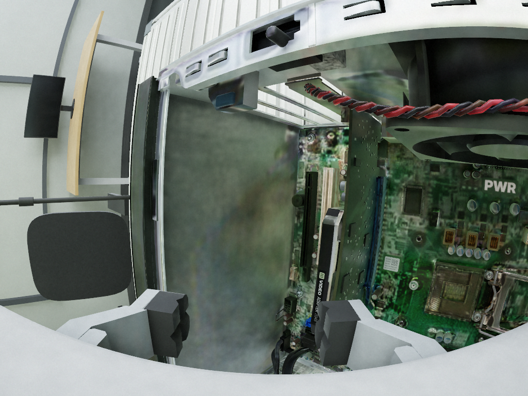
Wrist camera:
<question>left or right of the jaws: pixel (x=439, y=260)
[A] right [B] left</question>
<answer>A</answer>
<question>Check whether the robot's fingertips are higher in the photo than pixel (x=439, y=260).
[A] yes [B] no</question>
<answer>B</answer>
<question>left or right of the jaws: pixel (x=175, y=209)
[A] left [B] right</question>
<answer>A</answer>
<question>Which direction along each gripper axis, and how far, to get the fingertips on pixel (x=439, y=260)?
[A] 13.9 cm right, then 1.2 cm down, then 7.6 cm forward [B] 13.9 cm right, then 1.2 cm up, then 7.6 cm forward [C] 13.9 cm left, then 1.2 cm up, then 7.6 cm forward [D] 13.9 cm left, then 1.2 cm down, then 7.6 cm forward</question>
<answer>A</answer>
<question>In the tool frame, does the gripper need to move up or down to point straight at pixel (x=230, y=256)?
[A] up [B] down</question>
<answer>B</answer>
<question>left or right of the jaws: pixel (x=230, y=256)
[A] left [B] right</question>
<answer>A</answer>
